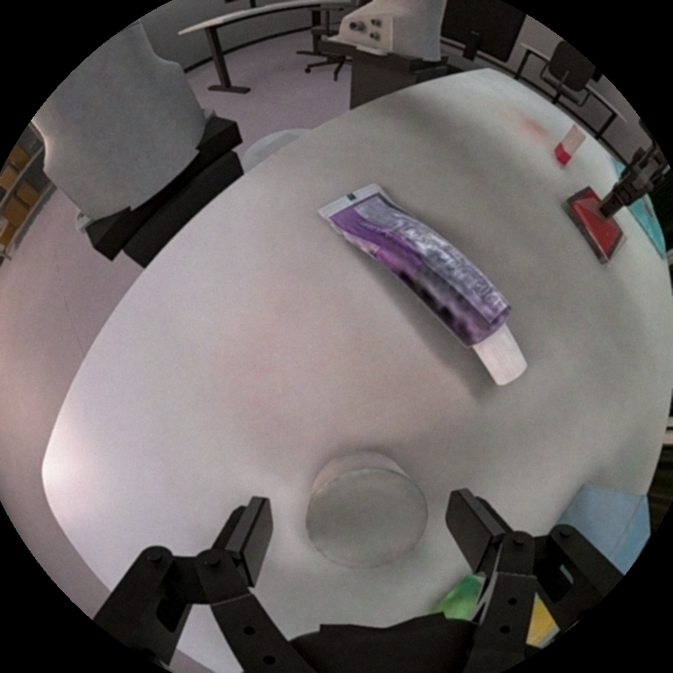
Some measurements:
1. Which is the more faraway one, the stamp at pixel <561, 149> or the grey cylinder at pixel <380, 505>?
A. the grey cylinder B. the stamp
B
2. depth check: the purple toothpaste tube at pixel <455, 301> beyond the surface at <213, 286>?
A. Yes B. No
B
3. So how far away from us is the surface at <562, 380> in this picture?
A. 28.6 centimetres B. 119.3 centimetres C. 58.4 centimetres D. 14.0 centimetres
D
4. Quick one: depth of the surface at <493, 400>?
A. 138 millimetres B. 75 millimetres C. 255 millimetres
A
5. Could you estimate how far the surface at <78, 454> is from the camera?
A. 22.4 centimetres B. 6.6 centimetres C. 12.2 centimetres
C
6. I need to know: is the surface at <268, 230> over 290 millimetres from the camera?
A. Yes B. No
B
